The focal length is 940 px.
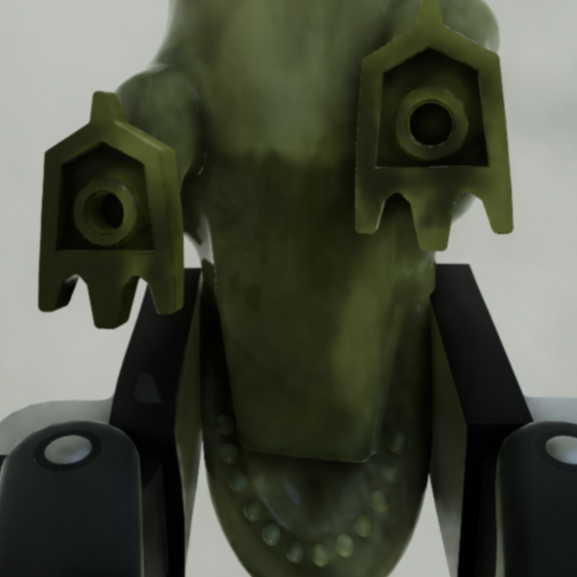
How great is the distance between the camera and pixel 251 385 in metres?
0.111

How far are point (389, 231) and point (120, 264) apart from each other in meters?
0.033

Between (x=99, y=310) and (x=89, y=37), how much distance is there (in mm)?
142

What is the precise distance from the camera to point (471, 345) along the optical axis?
0.105 meters

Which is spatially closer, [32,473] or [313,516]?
[32,473]

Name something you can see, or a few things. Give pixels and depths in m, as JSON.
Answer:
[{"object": "green toy", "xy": [338, 166], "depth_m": 0.105}]

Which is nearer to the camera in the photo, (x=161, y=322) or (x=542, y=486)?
(x=542, y=486)

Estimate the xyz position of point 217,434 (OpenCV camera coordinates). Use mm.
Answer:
(-9, 18, 119)

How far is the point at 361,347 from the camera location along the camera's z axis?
0.109 meters

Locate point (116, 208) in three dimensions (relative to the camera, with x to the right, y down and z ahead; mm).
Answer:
(-18, -8, 96)

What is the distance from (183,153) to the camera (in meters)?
0.103

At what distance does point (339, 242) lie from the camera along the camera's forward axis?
4.26 inches

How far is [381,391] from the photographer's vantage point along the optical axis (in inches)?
4.34

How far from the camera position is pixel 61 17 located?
217 millimetres

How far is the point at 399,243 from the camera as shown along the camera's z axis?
0.110 meters

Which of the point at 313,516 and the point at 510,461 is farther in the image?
the point at 313,516

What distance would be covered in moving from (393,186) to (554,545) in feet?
0.109
